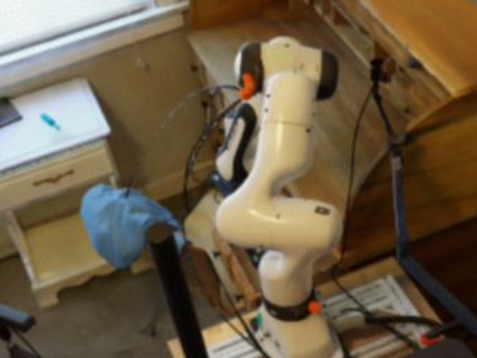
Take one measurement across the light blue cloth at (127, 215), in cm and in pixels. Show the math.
Real size ≈ 22.2 cm
Endpoints: (90, 239), (152, 199)
Apparent size = sqrt((152 - 90)^2 + (239 - 199)^2) = 74 px
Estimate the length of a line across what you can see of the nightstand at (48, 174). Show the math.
Real size ≈ 71.2 cm
Endpoints: (22, 95), (84, 282)
Apparent size = sqrt((84 - 22)^2 + (282 - 95)^2) = 197 px
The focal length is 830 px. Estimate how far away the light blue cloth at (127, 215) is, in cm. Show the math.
Depth = focal length * real size / apparent size = 830 * 22.2 / 74 = 249.0 cm
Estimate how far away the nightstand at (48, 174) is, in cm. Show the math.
Depth = focal length * real size / apparent size = 830 * 71.2 / 197 = 300.0 cm
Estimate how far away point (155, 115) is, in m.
3.249
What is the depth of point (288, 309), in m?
1.779
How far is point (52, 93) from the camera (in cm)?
293.6
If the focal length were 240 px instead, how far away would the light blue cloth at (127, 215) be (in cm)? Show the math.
Depth = focal length * real size / apparent size = 240 * 22.2 / 74 = 72.0 cm
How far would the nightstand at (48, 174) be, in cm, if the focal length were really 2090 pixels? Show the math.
Depth = focal length * real size / apparent size = 2090 * 71.2 / 197 = 755.4 cm
